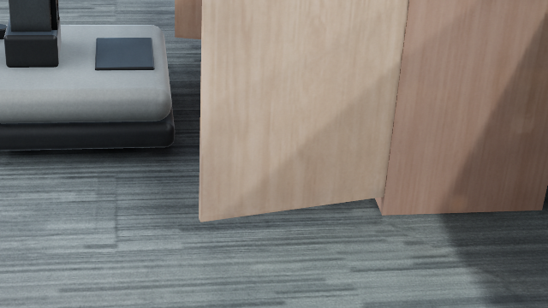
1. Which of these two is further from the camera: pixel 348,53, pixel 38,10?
pixel 38,10
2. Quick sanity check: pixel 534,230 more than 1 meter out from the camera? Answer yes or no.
yes
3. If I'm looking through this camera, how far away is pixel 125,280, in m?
2.03 meters
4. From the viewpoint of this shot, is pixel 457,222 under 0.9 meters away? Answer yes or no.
no
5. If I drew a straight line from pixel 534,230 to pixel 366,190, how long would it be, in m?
0.41 meters
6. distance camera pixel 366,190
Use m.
2.26 meters
